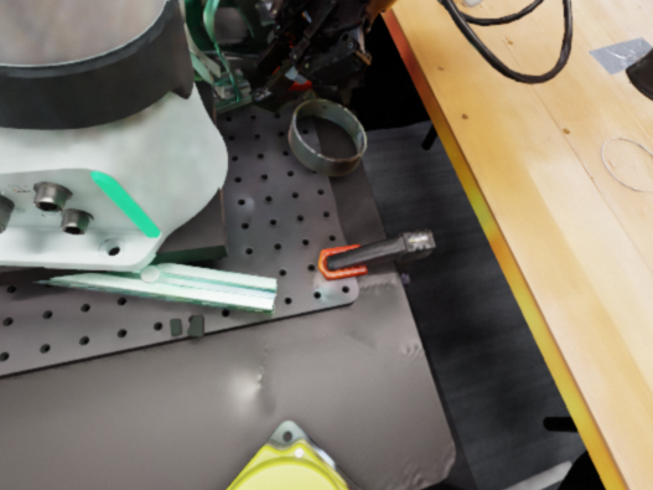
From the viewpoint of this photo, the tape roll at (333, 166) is 364 mm away.
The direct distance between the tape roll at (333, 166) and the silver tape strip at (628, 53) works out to 513 mm.
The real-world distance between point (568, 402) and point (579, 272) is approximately 123 mm.
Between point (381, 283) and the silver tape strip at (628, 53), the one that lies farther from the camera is the silver tape strip at (628, 53).
